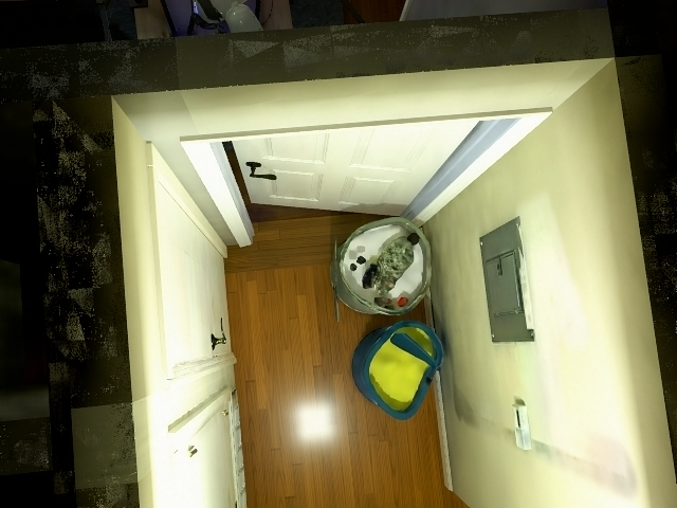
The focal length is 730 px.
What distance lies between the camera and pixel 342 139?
2.556 meters

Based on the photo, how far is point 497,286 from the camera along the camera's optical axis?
2536 mm

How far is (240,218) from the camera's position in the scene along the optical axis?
3.065 meters

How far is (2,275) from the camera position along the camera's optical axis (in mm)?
3569

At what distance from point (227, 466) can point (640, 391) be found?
77.38 inches

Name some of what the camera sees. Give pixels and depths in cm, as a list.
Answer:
- blue hamper (387, 380): 354.6 cm

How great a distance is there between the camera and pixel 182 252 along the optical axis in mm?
2326

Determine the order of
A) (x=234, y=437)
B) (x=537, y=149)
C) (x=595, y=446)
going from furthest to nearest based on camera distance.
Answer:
(x=234, y=437) → (x=537, y=149) → (x=595, y=446)

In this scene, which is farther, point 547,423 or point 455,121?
point 547,423

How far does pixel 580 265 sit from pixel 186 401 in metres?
1.141

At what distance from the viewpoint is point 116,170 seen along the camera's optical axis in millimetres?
1458

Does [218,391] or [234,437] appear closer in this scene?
[218,391]

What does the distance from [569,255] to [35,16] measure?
3.308m

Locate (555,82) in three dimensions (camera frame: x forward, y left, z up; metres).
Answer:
(1.674, -0.497, 0.393)

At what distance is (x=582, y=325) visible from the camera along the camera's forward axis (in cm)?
185.2

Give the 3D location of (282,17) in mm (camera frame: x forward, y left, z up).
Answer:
(3266, 248, 1054)

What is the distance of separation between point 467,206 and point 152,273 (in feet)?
4.914

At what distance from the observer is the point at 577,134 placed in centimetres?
177.6
